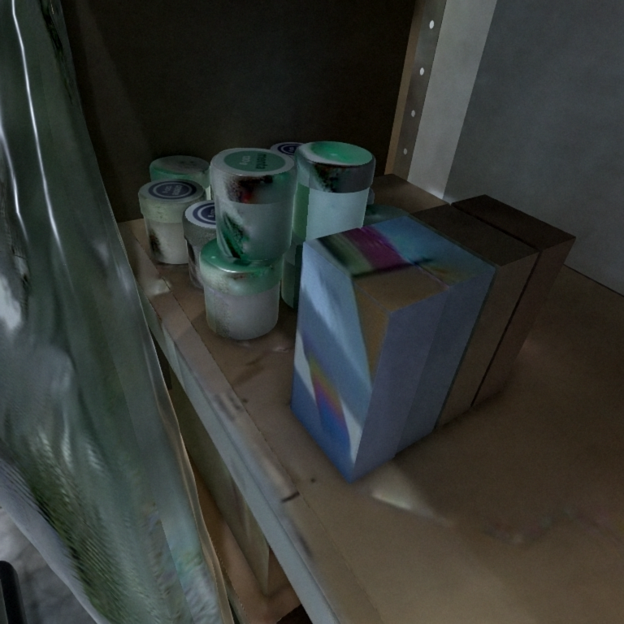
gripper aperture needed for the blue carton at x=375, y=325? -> 6.9 centimeters
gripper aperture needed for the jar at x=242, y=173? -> 5.2 centimeters
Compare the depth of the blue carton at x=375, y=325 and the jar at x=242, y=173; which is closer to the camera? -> the blue carton
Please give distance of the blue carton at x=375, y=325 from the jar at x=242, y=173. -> 14.0 centimeters
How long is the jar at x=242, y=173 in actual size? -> 7.6 centimeters
